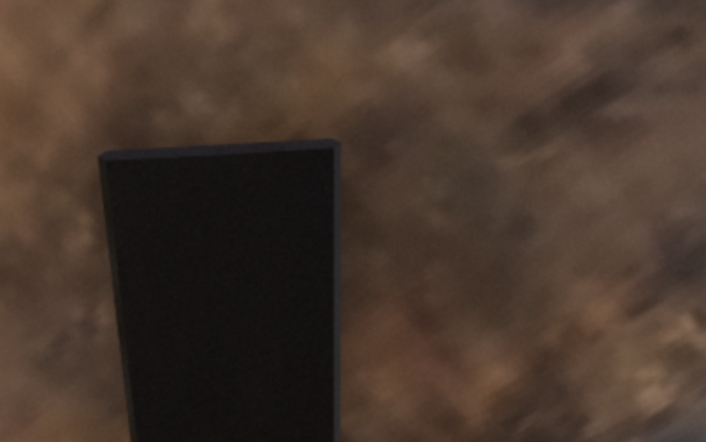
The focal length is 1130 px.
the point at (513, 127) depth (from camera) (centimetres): 9.9
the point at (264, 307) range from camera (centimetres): 8.0
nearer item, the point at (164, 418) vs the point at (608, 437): point at (164, 418)
